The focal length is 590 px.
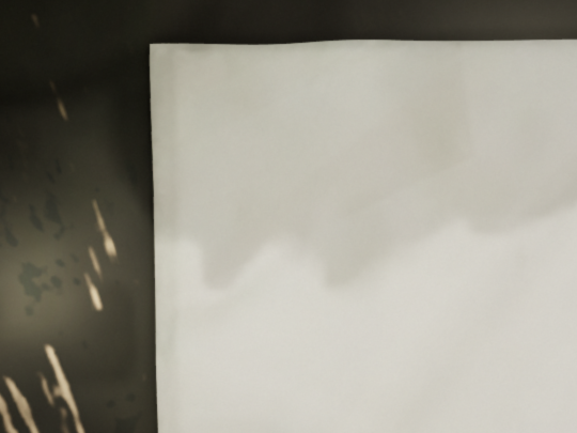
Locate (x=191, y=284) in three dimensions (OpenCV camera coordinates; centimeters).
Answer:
(-2.6, 1.8, 15.6)

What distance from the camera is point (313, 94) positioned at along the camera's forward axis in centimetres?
14.7

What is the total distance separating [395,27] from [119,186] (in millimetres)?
81

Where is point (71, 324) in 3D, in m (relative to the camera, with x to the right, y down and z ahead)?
(-0.059, 0.029, 0.155)

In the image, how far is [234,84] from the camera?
144 millimetres

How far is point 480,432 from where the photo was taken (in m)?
0.180

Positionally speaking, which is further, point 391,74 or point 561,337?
point 561,337

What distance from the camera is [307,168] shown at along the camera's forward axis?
0.152 m

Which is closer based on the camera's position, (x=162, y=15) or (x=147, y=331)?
(x=162, y=15)

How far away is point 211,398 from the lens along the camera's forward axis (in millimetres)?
165

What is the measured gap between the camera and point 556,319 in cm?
17.5

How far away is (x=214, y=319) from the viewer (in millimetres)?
159

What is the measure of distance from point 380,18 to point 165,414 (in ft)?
0.391

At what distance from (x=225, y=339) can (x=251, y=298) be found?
1.3 centimetres

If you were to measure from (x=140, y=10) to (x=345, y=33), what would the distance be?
51mm

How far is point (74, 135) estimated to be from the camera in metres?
0.142

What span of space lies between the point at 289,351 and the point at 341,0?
0.093 meters

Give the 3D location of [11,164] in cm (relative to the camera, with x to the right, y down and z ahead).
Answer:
(-7.1, -1.3, 14.1)

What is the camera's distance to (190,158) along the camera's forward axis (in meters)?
0.147

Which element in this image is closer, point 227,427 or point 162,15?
point 162,15
